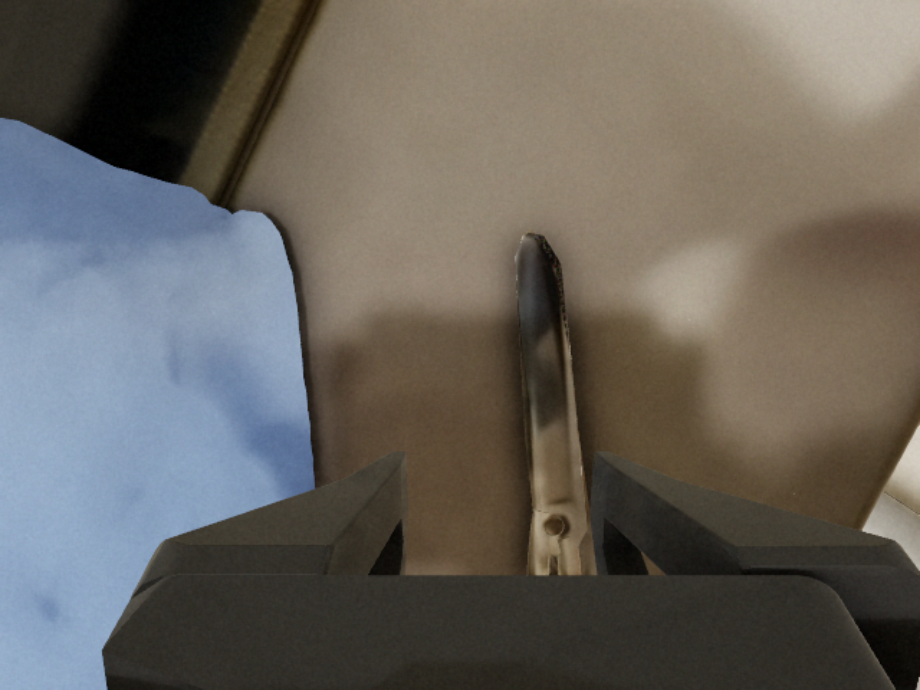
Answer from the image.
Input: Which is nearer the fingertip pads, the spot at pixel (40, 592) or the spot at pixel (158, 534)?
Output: the spot at pixel (158, 534)
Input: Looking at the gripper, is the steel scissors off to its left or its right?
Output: right
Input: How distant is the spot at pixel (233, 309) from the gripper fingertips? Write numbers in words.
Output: twelve centimetres
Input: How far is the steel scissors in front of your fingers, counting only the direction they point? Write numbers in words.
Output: ten centimetres
